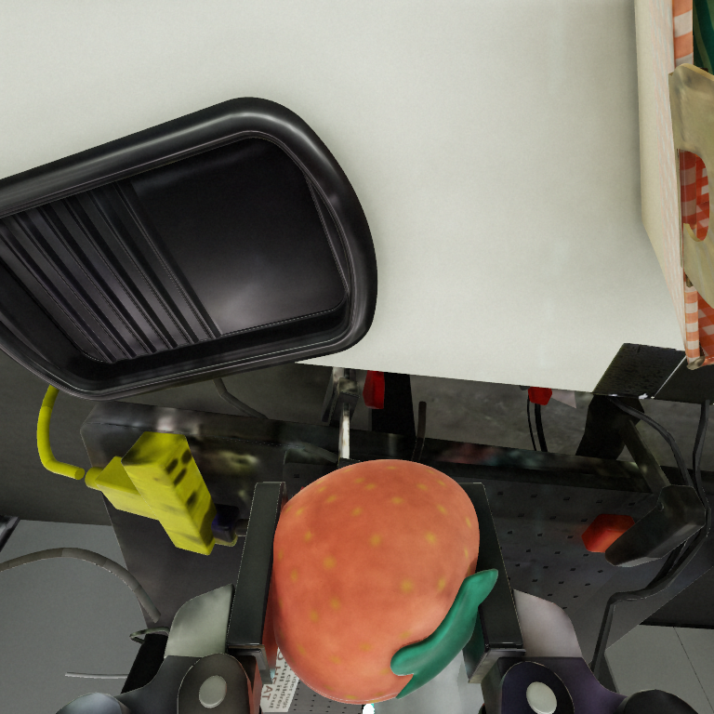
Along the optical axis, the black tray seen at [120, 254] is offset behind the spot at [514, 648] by 19.8 cm.
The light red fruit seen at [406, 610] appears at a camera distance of 7.9 cm.
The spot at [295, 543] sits 9.4 cm from the camera.
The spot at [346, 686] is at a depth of 8.7 cm.
